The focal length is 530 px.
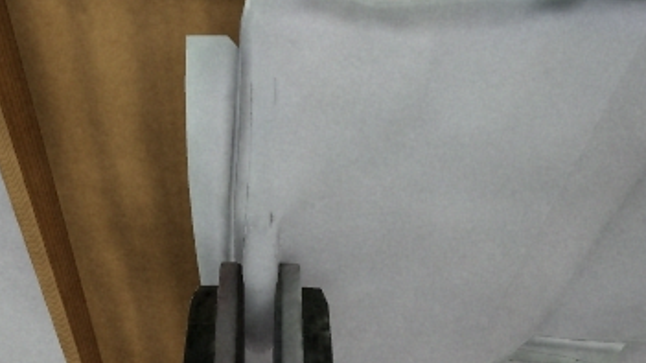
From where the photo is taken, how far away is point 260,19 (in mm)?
112

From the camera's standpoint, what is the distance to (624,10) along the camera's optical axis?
0.406 ft

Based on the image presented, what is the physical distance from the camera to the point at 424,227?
15.6 centimetres

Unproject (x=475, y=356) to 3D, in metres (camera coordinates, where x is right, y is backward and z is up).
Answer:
(0.053, -0.193, -0.062)

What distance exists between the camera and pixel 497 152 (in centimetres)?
14.2

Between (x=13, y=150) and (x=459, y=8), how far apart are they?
0.138 meters

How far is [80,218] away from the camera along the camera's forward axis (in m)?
0.203

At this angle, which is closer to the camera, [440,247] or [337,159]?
[337,159]

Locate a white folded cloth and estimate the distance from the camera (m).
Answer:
[496,153], 0.143 m

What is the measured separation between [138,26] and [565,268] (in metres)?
0.159

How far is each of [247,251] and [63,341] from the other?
0.154 meters

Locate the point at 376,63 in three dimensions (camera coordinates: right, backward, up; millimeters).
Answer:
(11, -124, 26)

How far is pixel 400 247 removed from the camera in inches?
6.29

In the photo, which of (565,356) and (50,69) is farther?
(565,356)

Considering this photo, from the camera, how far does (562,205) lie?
0.514 feet

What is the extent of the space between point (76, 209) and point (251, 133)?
0.372 ft

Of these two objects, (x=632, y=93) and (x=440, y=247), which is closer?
(x=632, y=93)

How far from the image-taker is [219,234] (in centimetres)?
13.5
